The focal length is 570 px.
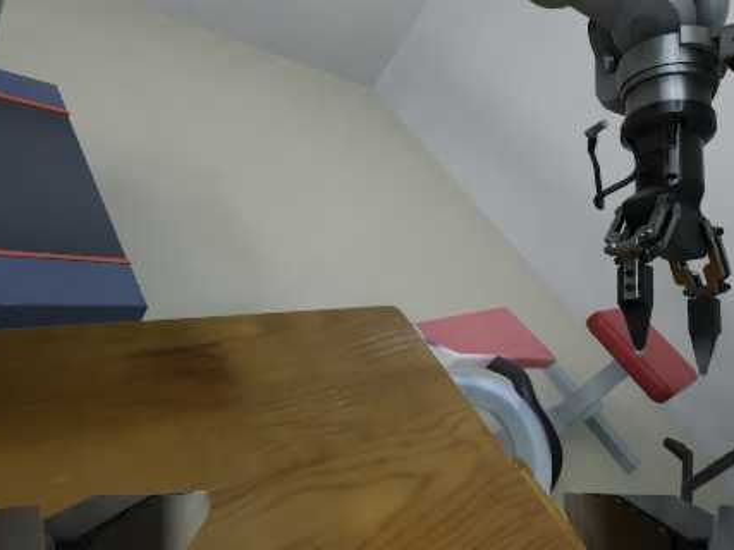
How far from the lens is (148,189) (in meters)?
1.723

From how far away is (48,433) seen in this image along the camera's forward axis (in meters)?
0.286

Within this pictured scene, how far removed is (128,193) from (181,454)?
1500 millimetres

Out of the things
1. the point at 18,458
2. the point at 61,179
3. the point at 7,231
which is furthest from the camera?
the point at 61,179

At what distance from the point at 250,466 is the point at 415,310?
5.744 feet

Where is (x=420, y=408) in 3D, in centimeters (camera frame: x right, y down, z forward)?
(4.3, 10.7, 45.9)

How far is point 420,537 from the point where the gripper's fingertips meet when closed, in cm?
24.4

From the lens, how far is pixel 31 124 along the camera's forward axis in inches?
51.23

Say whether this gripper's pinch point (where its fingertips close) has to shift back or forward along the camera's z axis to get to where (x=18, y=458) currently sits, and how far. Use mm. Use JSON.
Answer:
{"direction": "forward", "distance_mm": 124}

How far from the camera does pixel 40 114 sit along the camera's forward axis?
1.346 m

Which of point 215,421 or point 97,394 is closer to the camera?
point 97,394

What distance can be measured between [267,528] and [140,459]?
0.076m

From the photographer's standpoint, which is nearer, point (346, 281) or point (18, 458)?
point (18, 458)

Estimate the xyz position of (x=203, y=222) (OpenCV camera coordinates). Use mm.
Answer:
(-493, -159, 1754)

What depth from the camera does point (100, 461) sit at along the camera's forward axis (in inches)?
11.40

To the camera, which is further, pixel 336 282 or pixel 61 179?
pixel 336 282

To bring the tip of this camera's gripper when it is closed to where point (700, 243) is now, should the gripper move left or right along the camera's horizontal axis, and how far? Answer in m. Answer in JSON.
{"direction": "right", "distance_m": 0.250}

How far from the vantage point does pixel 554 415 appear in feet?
6.158

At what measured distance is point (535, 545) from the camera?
0.414m

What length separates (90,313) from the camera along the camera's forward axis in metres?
1.038

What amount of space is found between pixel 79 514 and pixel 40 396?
0.233 m

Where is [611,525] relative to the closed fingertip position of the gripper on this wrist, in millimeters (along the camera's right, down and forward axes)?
(42, -9, -37)

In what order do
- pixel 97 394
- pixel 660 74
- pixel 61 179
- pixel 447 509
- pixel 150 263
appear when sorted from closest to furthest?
pixel 97 394 → pixel 447 509 → pixel 660 74 → pixel 61 179 → pixel 150 263

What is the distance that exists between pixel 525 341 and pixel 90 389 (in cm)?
144.7

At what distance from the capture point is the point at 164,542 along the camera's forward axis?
0.379ft

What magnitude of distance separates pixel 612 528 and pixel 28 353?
1.003ft

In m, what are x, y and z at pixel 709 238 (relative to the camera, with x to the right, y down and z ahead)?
(0.260, -0.028, 0.423)
